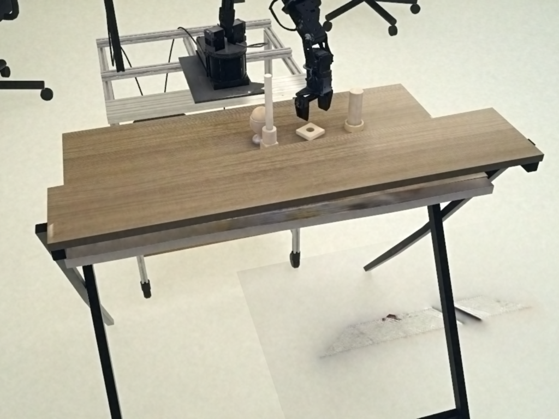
How far does the square block seen at (304,131) sit from the thick cylinder seen at (352,114) (cm)? A rough figure will do. Use a full sentence.
The straight-line distance between the thick cylinder seen at (352,114) and the square block seen at (304,131) is 11cm.
i need the depth for the thin cylinder seen at (268,103)
Answer in cm. A rough figure will do. Use a full sentence.
The distance between the lens and the thin cylinder seen at (268,103) is 124cm.
I need to know if the square block seen at (304,131) is closer than 110cm to the camera. (Y/N)
N.
Which is at a greater distance from the camera, the thick cylinder seen at (352,114) or the spot at pixel (292,172)? Use a full sentence.
Comparing the thick cylinder seen at (352,114) with the spot at pixel (292,172), the object at greater depth is the thick cylinder seen at (352,114).
Along the viewing direction, how far away is the spot at pixel (156,38) (cm)? A rough figure will do. Use a full sentence.
The spot at pixel (156,38) has a depth from the camera of 181cm.
The spot at pixel (194,230) further away than the spot at pixel (203,207)? (Y/N)
Y.
Can you tell how far the spot at pixel (445,153) is from the camera (cm)? A rough figure will do. Use a full sentence.
The spot at pixel (445,153) sits 107cm from the camera.
Assess if the spot at pixel (256,163) is at a larger distance from the camera than the spot at pixel (444,280). (Y/N)
N.
